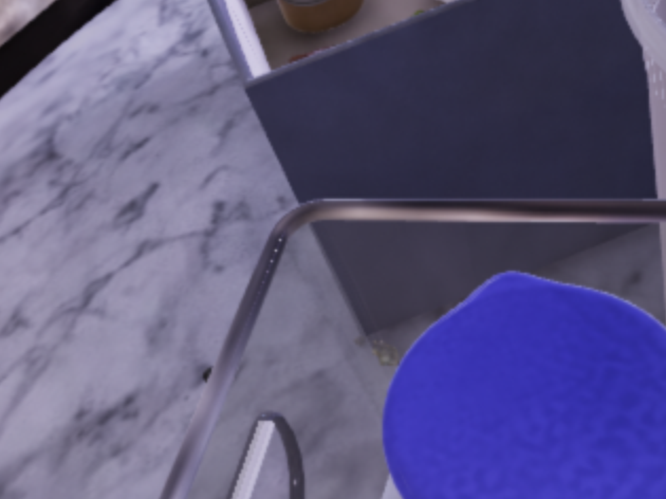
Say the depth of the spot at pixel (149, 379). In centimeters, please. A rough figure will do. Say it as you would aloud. twenty-nine centimetres
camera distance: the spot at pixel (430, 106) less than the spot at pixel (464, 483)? no
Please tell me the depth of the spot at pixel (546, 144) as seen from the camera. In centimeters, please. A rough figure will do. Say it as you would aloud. twenty-two centimetres
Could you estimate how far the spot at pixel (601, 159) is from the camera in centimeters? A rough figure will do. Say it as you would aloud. twenty-three centimetres
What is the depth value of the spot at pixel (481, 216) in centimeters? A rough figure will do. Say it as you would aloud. twelve centimetres
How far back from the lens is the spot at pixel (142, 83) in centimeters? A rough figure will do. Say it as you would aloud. forty-four centimetres
